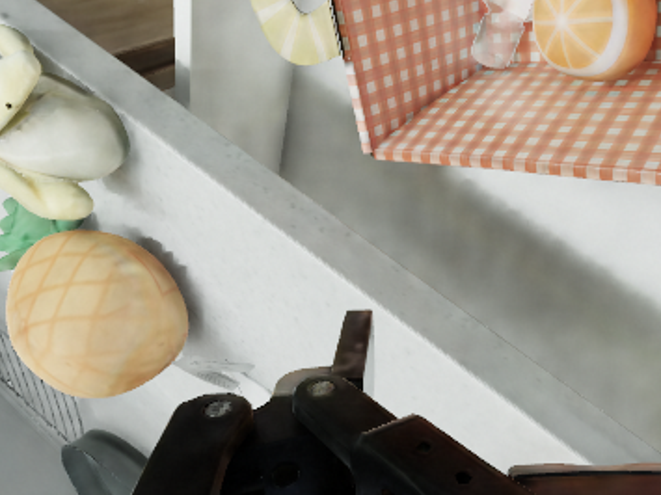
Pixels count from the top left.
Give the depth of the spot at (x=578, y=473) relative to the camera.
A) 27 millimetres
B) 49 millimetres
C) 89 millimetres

C)

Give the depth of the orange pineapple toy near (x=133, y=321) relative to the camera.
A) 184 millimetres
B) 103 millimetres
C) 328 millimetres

C)

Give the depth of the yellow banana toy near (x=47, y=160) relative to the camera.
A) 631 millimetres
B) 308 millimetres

B)

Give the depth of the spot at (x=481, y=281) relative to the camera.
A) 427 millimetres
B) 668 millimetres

A)

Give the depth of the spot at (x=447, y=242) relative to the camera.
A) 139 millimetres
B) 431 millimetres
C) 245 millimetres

B)

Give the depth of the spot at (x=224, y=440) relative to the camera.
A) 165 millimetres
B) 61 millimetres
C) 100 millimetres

C)

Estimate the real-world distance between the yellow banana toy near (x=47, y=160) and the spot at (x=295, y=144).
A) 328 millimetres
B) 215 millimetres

B)

